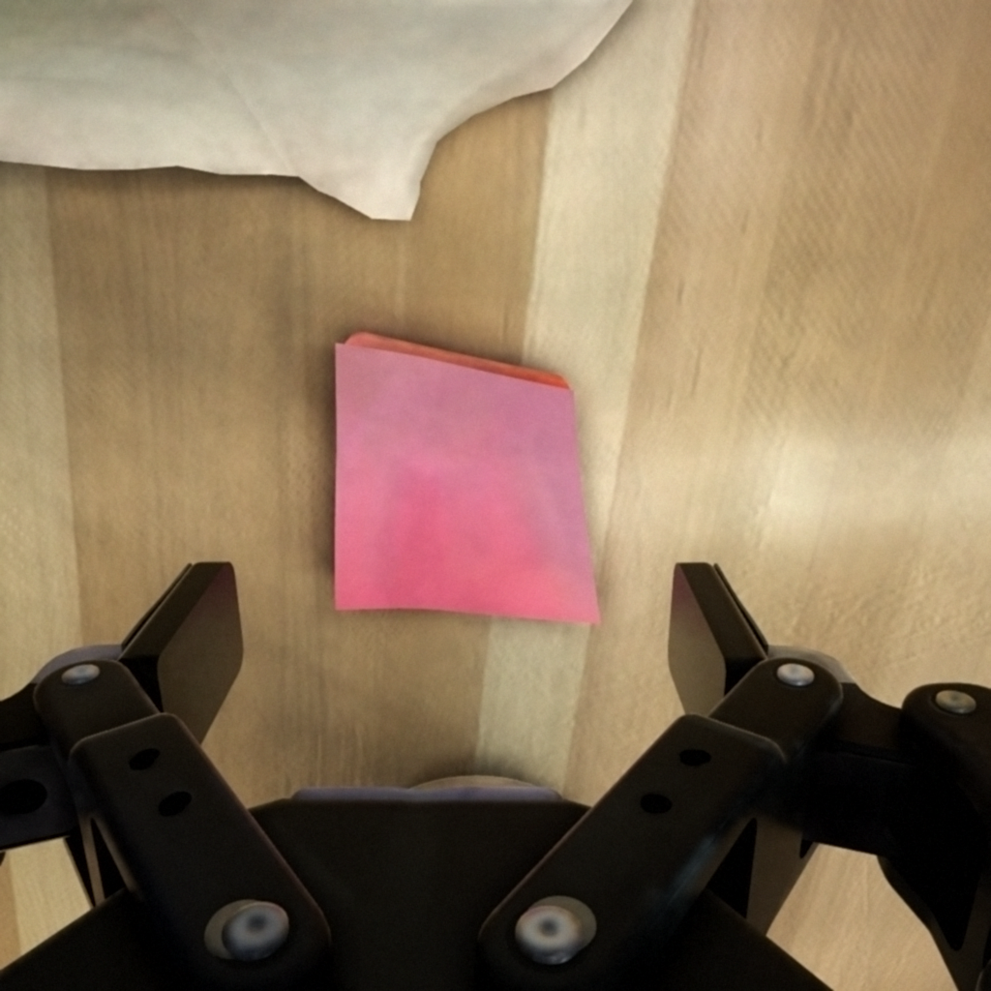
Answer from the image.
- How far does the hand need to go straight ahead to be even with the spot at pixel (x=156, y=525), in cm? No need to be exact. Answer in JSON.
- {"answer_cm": 5}
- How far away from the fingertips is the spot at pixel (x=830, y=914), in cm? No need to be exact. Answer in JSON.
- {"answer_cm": 18}
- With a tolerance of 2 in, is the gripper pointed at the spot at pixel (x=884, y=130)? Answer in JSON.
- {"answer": false}
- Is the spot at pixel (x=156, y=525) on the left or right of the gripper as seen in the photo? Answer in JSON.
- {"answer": "left"}
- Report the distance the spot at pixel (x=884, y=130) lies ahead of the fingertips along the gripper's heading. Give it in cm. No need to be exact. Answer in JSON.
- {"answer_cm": 5}
